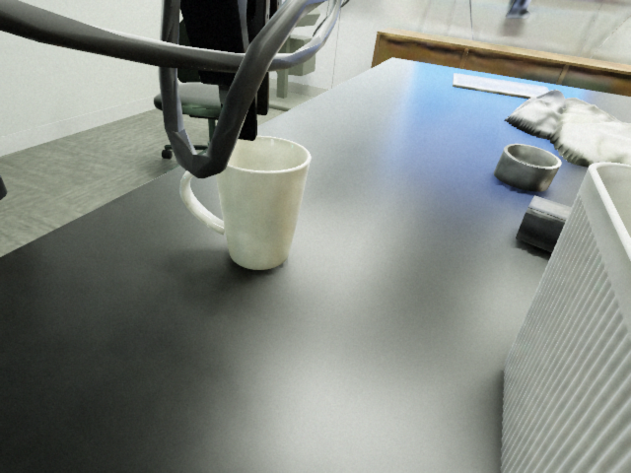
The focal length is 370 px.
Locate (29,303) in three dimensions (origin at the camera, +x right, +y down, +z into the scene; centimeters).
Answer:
(-22.9, 5.3, 29.2)

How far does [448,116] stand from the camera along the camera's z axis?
0.888 m

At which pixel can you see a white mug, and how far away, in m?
[255,211], 0.302 m

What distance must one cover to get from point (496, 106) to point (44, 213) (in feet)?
6.087

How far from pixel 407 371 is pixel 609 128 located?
77.8cm

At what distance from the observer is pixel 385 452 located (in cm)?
22.3

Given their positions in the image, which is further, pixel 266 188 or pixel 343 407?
pixel 266 188

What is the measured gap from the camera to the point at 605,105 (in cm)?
119.5

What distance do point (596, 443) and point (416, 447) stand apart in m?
0.131

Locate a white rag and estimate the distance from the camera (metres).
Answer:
(532, 112), 0.840 metres

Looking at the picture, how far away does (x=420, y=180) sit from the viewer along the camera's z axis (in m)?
0.561

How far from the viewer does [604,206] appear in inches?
6.34

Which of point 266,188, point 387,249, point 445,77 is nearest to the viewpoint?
point 266,188

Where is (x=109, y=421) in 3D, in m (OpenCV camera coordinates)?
(-0.125, 0.113, 0.223)

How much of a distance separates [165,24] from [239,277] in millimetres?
257

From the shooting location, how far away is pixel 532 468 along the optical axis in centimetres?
16.6

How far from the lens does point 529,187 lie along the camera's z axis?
0.565m

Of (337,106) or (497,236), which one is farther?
(337,106)

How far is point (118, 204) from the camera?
0.423 m
